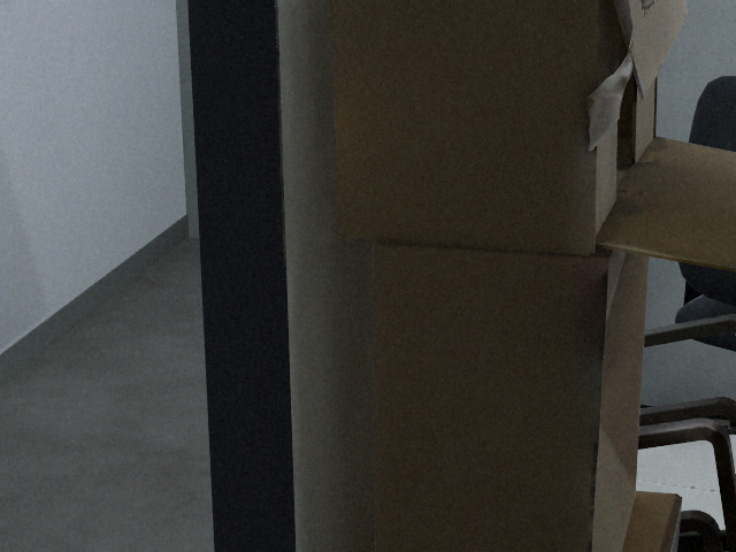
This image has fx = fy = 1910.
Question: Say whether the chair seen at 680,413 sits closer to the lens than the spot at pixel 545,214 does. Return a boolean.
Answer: false

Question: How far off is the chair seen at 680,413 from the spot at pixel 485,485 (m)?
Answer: 1.26 m

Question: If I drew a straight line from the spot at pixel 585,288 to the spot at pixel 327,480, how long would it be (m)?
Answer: 0.50 m

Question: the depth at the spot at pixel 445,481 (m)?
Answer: 2.31 m

